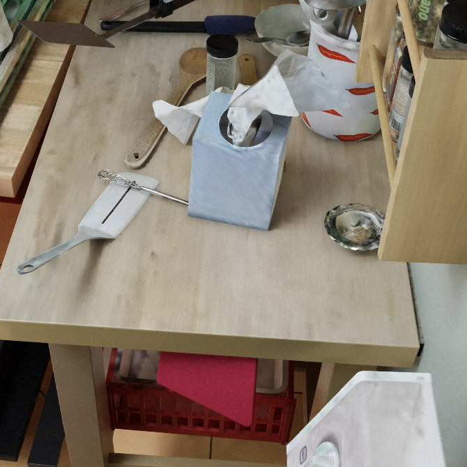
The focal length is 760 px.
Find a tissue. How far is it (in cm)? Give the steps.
Pixel: (297, 83)
Endpoints: (228, 105), (324, 75)
Size in the image = sqrt((324 - 228)^2 + (105 - 75)^2) = 101 px
Actual size ≈ 12.2 cm
Depth = focal length * actual size / size in the image = 760 * 12.2 / 101 = 91.8 cm
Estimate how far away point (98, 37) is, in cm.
107.1
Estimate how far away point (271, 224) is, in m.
1.062
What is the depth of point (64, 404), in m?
1.225
